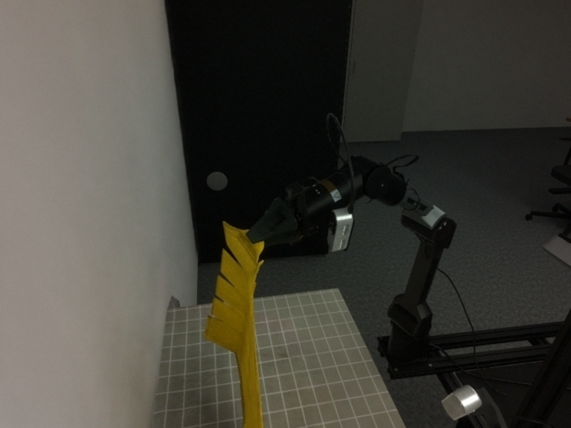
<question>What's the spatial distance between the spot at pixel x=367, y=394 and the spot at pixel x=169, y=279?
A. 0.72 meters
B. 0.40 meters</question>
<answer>A.</answer>
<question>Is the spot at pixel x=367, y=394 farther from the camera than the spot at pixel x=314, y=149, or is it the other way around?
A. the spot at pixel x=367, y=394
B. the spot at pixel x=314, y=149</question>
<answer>B.</answer>
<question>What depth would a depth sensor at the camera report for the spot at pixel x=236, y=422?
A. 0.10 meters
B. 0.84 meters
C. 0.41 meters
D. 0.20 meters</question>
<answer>B.</answer>
